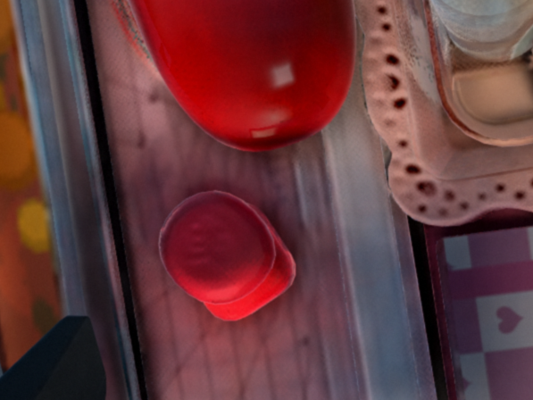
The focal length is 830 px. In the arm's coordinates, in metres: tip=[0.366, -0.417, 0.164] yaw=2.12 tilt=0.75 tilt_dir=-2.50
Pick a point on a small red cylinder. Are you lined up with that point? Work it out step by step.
Small red cylinder: at (229, 232)
Going straight down, the gripper lands at: (395, 283)
Gap right in the picture: about -0.049 m
Gap up in the picture: about 0.016 m
Picture right, in the arm's axes = (cos(yaw), sin(yaw)) = (cos(2.12), sin(2.12)) = (-0.522, 0.853)
Picture up, in the arm's axes = (-sin(yaw), cos(yaw)) = (-0.853, -0.522)
Move = gap right * picture right + gap up * picture up = -0.049 * (-0.522, 0.853) + 0.016 * (-0.853, -0.522) = (0.012, -0.050) m
Target = tip + move = (0.366, -0.417) + (0.012, -0.050) = (0.378, -0.467) m
Length of the move = sqrt(0.012^2 + (-0.050)^2) = 0.051 m
Lined up (within 0.02 m)? 0.051 >= 0.02, so no
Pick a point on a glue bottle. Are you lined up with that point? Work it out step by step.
Glue bottle: at (500, 8)
Going straight down, the gripper lands at: (395, 283)
Gap right in the picture: about 0.027 m
Gap up in the picture: about 0.070 m
Picture right, in the arm's axes = (cos(yaw), sin(yaw)) = (cos(2.12), sin(2.12)) = (-0.522, 0.853)
Picture up, in the arm's axes = (-sin(yaw), cos(yaw)) = (-0.853, -0.522)
Move = gap right * picture right + gap up * picture up = 0.027 * (-0.522, 0.853) + 0.070 * (-0.853, -0.522) = (-0.074, -0.014) m
Target = tip + move = (0.366, -0.417) + (-0.074, -0.014) = (0.292, -0.431) m
Length of the move = sqrt((-0.074)^2 + (-0.014)^2) = 0.075 m
Lined up (within 0.02 m)? 0.075 >= 0.02, so no
